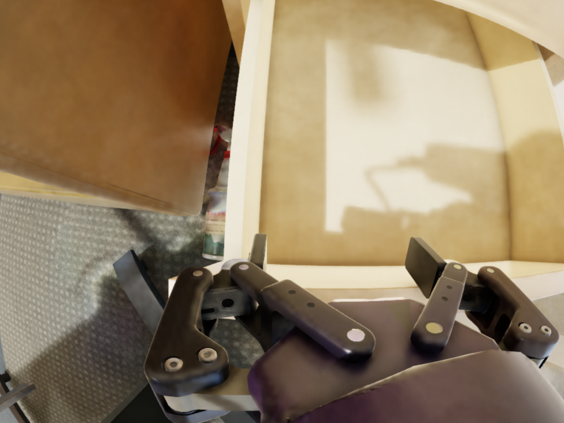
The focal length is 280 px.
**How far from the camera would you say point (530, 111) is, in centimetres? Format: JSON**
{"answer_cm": 21.5}

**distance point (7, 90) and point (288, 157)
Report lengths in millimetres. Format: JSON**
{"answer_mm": 251}

